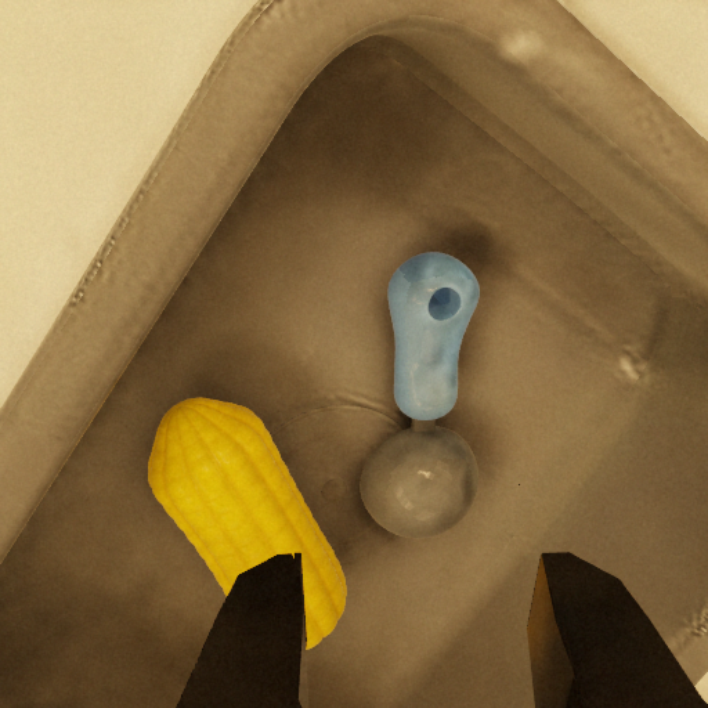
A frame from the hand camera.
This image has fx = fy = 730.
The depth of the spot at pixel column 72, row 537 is 205 millimetres.
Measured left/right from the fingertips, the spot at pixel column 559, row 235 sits 48 millimetres to the right.
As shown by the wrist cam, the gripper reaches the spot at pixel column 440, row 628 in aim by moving down.
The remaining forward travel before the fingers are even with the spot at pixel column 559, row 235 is 113 millimetres.
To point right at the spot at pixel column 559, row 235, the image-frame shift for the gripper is up.
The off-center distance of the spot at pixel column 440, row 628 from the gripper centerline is 18 millimetres to the right.
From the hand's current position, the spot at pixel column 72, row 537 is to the left.
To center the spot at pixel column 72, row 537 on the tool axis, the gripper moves 91 millimetres to the left and 52 millimetres down.
